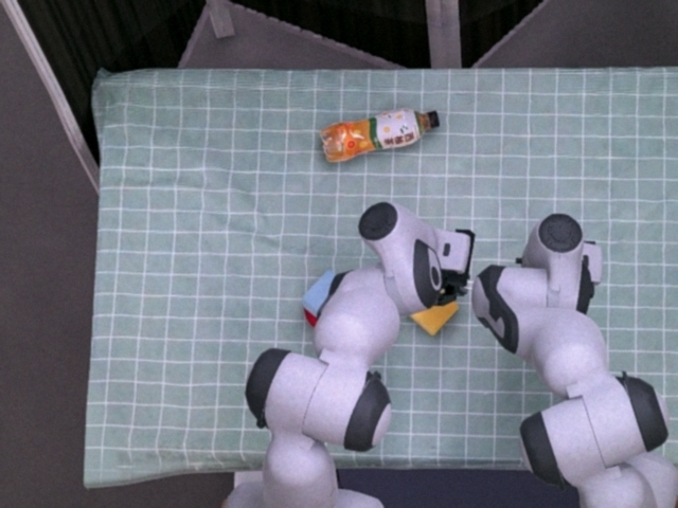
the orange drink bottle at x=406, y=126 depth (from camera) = 4.42 m.
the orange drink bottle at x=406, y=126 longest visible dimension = 0.19 m.
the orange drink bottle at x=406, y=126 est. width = 0.06 m.
